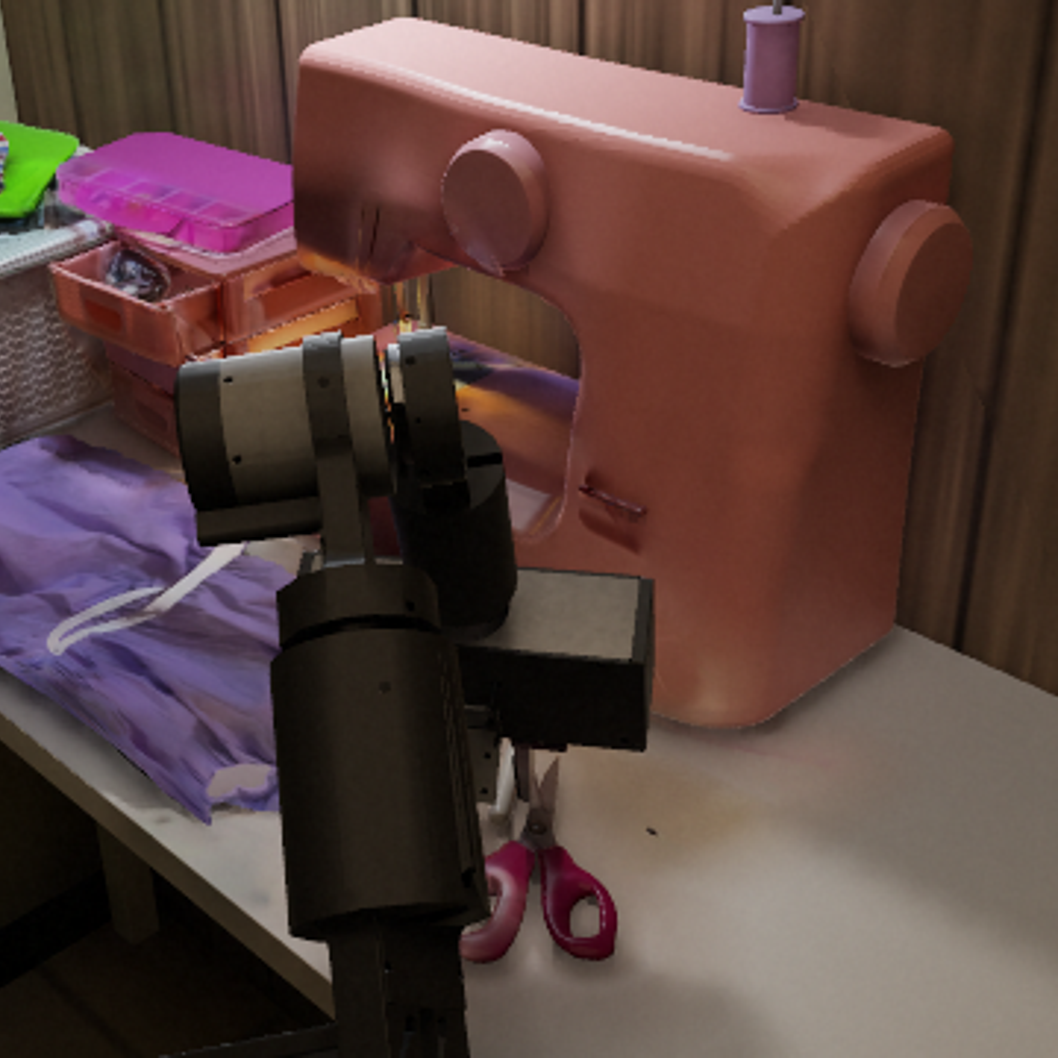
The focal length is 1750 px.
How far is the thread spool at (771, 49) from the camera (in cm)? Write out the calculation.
True size ≈ 5.0 cm
Opposite edges: (767, 114), (774, 15)
Apparent size = √((774 − 767)² + (114 − 15)²) = 99 px
Distance = focal length × true size / apparent size = 1750 × 5.0 / 99 = 88.4 cm
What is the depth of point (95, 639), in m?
1.032
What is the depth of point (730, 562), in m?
0.895
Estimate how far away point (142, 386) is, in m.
1.275
